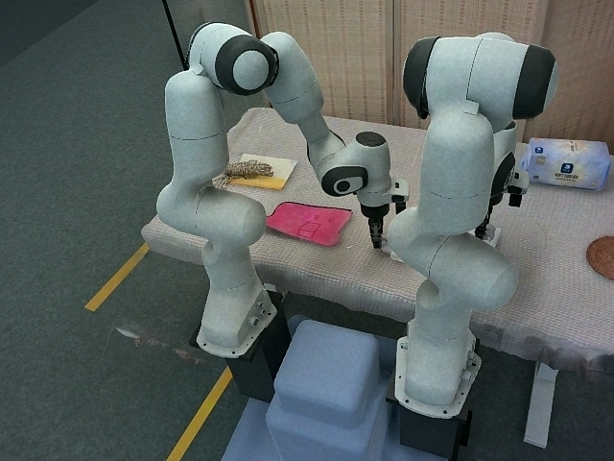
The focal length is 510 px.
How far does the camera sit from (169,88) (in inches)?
36.38

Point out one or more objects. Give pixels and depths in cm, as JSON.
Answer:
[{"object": "pink cloth", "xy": [323, 222], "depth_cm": 152.1}, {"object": "light blue tissue pack", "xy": [559, 164], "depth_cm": 145.8}]

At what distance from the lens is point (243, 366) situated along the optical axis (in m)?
1.438

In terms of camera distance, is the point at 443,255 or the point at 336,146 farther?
the point at 336,146

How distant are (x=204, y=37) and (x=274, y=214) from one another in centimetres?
71.0

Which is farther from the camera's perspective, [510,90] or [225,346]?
[225,346]

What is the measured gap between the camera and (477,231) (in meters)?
1.286

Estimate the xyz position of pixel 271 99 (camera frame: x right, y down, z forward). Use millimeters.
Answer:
(-71, -264, 1033)

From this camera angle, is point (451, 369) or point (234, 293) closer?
point (451, 369)

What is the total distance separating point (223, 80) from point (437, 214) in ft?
1.415

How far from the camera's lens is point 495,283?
83.8 centimetres

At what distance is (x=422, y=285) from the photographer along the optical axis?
103.1 cm

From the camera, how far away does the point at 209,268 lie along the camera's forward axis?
45.79 inches

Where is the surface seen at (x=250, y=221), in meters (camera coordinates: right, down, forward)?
(-0.113, -0.018, 1.028)

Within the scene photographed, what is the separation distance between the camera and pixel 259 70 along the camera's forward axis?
2.905 feet

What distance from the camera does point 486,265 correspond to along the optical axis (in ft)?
2.786

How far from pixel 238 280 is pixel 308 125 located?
39.8 cm

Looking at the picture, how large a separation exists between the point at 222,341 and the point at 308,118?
1.849 feet
